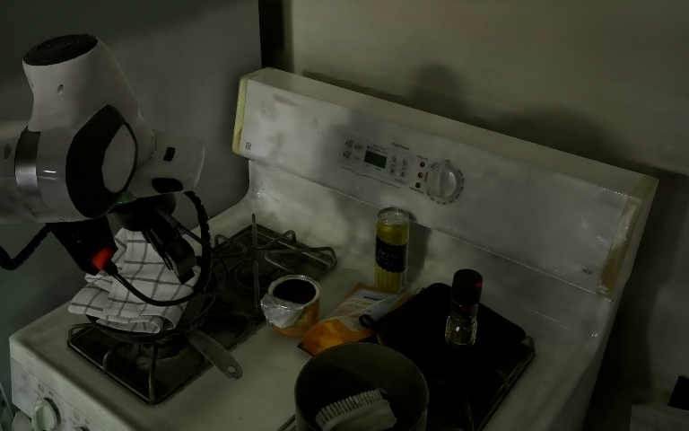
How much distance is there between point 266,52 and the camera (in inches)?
59.32

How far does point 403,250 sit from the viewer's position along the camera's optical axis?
1117 millimetres

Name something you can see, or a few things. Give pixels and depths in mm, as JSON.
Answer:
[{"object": "black mat", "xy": [418, 333], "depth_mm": 999}, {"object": "oven knob", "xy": [441, 180], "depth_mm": 1056}, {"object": "frying pan", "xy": [222, 360], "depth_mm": 866}, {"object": "yellow drink can", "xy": [392, 263], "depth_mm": 1125}, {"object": "open can", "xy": [290, 319], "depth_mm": 1036}, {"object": "grate", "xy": [82, 327], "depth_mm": 1040}]

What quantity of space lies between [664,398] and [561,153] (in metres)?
0.59

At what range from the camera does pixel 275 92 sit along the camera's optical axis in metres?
1.24

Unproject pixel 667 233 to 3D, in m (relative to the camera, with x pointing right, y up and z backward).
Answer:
(0.552, -0.031, -1.138)

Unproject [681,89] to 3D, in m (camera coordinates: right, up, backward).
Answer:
(0.519, 0.194, -1.024)

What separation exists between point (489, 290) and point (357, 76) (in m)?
0.53

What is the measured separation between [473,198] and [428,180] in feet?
0.26

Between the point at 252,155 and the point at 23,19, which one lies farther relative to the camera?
the point at 252,155

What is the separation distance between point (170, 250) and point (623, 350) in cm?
93.2

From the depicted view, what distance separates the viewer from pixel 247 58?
132.7 centimetres

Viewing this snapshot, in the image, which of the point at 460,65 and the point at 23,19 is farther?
the point at 460,65

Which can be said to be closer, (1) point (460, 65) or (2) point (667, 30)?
(2) point (667, 30)

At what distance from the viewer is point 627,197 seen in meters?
0.92

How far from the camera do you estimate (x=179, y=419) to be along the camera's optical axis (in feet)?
3.06

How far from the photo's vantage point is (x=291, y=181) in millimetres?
1340

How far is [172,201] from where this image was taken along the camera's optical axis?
772 mm
